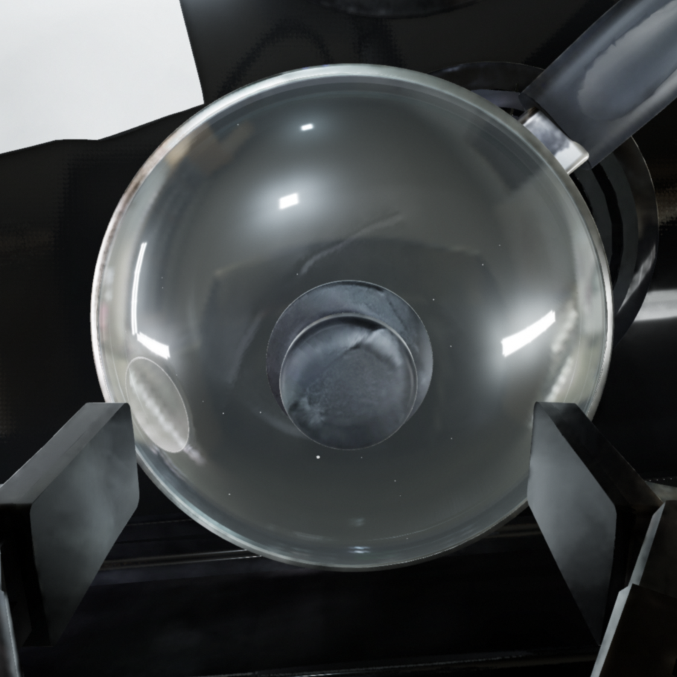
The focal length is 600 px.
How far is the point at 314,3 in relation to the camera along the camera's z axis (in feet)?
0.939

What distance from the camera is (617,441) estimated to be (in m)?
0.339

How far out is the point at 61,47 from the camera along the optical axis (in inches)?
11.47

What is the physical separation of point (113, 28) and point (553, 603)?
0.351m

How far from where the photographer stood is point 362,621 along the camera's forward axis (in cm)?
30.1

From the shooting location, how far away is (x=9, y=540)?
0.076 meters

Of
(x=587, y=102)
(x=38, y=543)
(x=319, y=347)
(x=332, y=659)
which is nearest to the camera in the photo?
(x=38, y=543)

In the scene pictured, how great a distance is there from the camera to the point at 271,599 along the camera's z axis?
0.324m

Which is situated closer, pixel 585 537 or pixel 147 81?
pixel 585 537

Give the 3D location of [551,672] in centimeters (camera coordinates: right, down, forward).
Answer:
(9.4, 14.8, 26.6)

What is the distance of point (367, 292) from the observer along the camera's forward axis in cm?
19.6

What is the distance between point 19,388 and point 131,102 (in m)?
0.168

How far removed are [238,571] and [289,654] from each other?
77 mm

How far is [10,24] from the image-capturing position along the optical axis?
0.948 feet

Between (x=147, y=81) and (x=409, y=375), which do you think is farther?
(x=147, y=81)

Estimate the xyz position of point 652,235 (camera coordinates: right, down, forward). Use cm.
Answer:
(16.0, -5.3, 30.4)
